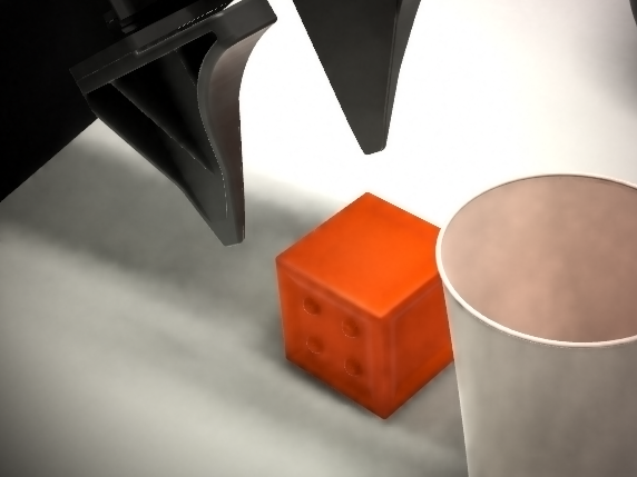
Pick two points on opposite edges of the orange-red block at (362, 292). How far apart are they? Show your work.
Physical size: about 8.4 cm
Opposite edges: (353, 201), (375, 414)
Size in pixels = sqrt((375 - 353)^2 + (414 - 201)^2) = 214 px
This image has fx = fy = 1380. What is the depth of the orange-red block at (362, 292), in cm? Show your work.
Distance from the camera = focal length * physical size / size in pixels = 1380 * 8.4 / 214 = 54.2 cm
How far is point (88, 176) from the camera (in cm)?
66.4
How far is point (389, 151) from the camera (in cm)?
67.0
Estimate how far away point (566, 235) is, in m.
0.483
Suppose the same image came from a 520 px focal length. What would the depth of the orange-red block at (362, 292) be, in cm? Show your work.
Distance from the camera = focal length * physical size / size in pixels = 520 * 8.4 / 214 = 20.4 cm
